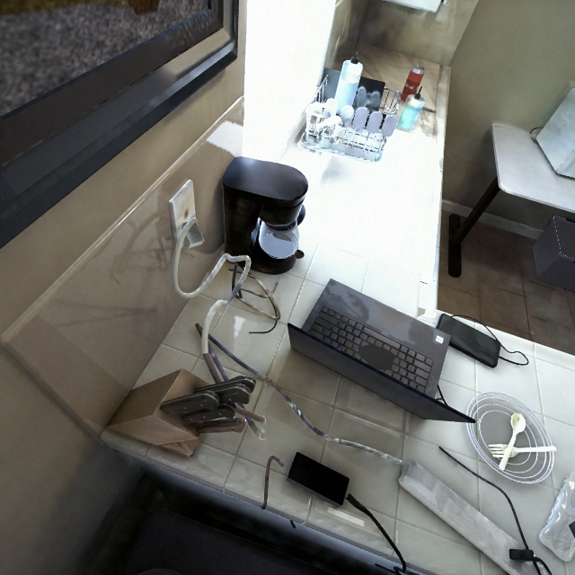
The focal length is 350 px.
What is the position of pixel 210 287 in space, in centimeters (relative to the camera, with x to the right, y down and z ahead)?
(-19.2, -0.1, 88.9)

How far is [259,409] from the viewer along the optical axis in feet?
2.36

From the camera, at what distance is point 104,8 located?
0.35 m

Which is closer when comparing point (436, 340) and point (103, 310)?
point (103, 310)

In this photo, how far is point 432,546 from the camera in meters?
0.61

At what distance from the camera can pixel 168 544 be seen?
83.8 centimetres

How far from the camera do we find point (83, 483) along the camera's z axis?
66.4cm

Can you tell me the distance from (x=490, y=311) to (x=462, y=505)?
187.3 cm

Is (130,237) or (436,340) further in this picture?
(436,340)

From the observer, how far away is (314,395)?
75.3 cm

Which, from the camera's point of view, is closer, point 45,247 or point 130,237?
point 45,247

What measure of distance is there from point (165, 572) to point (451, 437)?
65.1 centimetres

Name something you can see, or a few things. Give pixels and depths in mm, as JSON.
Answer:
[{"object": "black laptop", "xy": [416, 349], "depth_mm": 830}, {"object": "dish drying equipment", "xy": [361, 139], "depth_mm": 1420}, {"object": "white power strip", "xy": [409, 480], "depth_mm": 650}, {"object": "black coffee maker", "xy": [271, 201], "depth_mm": 759}, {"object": "soap bottle", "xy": [350, 84], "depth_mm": 1354}, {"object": "clear plastic plate", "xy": [482, 431], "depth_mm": 754}]

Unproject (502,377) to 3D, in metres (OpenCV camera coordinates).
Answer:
(0.513, 0.215, 0.847)

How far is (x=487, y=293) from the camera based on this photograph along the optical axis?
232.3 centimetres

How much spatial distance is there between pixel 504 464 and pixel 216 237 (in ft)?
2.61

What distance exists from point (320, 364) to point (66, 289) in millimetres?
533

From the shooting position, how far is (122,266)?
0.53m
